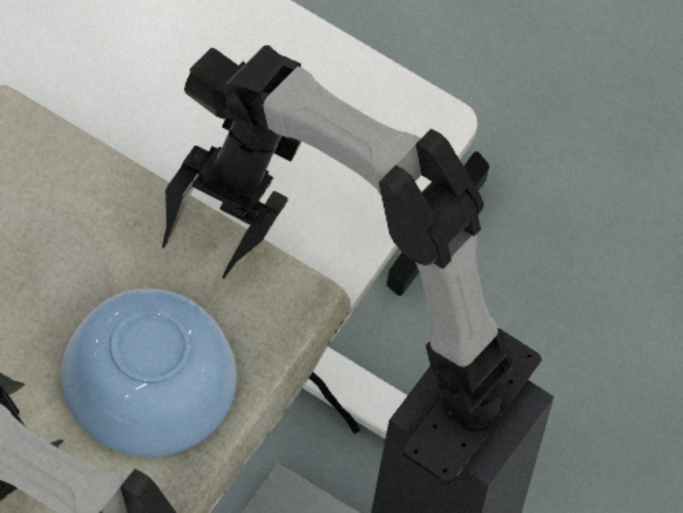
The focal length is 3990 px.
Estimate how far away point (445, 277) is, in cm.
440.1
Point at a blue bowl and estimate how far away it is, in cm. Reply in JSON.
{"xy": [165, 402], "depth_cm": 445.4}
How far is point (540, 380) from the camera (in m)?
5.453
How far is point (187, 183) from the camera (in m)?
4.544
